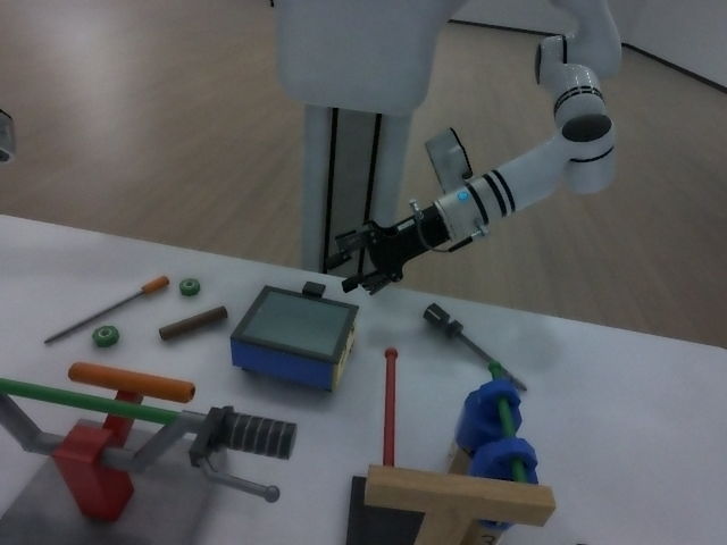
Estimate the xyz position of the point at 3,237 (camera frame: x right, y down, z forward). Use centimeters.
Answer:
(-56.3, -5.4, 69.7)

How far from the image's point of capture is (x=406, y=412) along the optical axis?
20.01 inches

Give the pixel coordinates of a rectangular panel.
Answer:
[278, 341]

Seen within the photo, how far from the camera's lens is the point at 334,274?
97.3 centimetres

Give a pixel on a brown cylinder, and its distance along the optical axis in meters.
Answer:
(198, 323), 0.571 meters

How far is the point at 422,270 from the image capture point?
2064mm

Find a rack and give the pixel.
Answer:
(416, 516)

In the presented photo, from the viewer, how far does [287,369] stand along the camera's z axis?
498mm

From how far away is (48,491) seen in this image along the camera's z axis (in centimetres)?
38.1

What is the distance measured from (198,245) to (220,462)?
1.757m

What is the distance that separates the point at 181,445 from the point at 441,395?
0.949 feet

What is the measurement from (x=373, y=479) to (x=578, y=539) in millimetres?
260

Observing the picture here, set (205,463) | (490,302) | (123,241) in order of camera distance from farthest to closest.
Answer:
(490,302) > (123,241) > (205,463)

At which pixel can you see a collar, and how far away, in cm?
(109, 336), 53.8 cm

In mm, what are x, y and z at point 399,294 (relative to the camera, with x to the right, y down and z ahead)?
(55, 34, 686)

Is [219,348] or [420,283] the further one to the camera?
[420,283]

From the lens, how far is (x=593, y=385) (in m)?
0.574

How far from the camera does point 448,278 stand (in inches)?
80.08

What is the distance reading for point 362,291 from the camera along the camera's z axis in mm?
683

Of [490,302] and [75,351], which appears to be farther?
[490,302]

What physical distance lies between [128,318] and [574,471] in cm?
56.2
